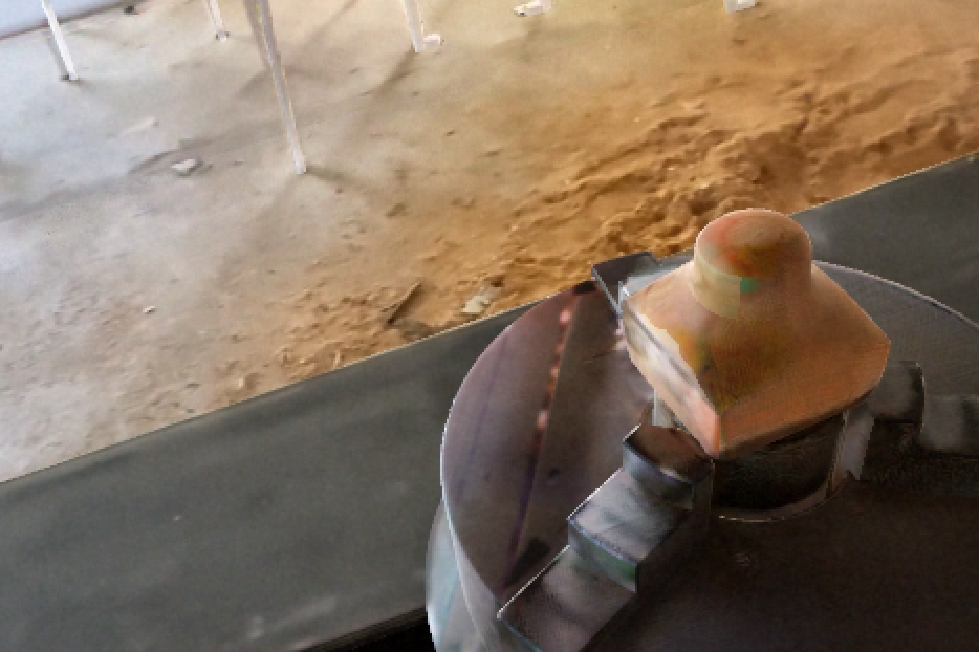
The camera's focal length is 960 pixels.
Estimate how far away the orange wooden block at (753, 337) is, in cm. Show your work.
Real size ≈ 5.2 cm
Opposite edges: (668, 404), (830, 278)
Size in pixels = √((830 − 668)² + (404 − 278)²) = 205 px
Distance from the camera = focal length × real size ÷ size in pixels = 960 × 5.2 ÷ 205 = 24.4 cm
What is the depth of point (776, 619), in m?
0.24
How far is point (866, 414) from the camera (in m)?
0.25
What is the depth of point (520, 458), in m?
0.29
